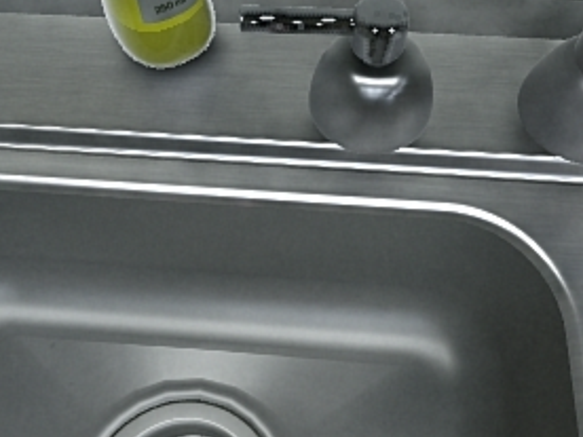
> Of the spot at <203, 100> and the spot at <474, 404>, which one is farther from the camera?
I think the spot at <474, 404>.
> Range to the spot at <49, 429>?
Approximately 386 mm.
> What distance is the spot at <425, 281> from the camera at?
Approximately 371 mm.
> what depth is the spot at <108, 338> at
402 mm, roughly.
